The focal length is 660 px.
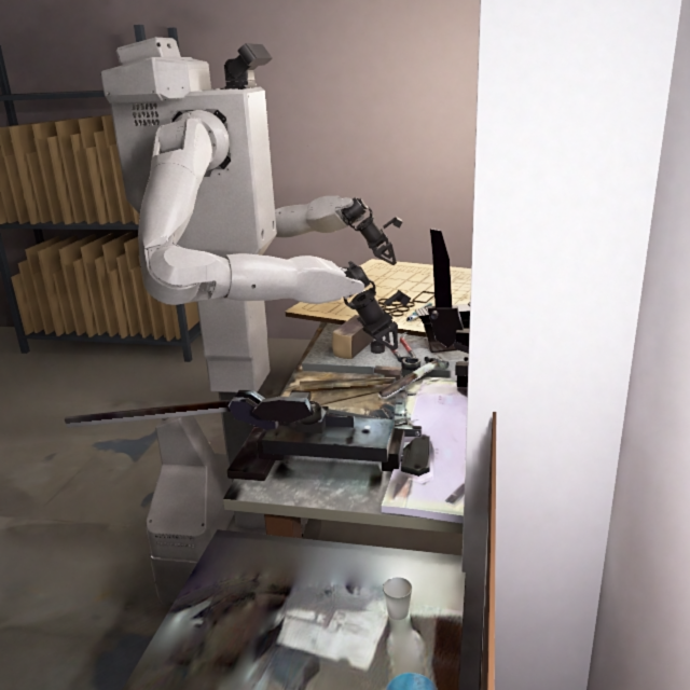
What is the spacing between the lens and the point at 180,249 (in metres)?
1.399

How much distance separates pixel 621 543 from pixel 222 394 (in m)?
1.375

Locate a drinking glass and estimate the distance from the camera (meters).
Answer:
(395, 594), 1.155 meters

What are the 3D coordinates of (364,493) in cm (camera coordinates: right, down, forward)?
(4.1, 30.2, 135.2)

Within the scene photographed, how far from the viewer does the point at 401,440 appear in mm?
1439

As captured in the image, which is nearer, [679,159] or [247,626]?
[679,159]

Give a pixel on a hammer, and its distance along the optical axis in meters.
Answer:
[391, 391], 1.721 meters

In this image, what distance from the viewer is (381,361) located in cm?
188.3

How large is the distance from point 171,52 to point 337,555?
1.380 m

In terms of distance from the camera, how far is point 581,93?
2.887 feet

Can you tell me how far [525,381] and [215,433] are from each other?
257.8 centimetres

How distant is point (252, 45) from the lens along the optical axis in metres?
1.722

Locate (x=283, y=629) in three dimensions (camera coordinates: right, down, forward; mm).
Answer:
(-105, 481, 1124)

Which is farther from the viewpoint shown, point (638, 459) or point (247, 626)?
point (247, 626)

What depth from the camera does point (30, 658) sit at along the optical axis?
7.046 ft

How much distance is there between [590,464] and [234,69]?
132.6cm

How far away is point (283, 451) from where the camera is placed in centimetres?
141.7

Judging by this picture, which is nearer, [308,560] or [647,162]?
[647,162]

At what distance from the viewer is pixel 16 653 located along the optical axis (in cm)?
216.6

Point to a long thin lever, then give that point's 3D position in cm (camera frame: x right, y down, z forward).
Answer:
[154, 411], at (-43.0, 15.0, 150.2)
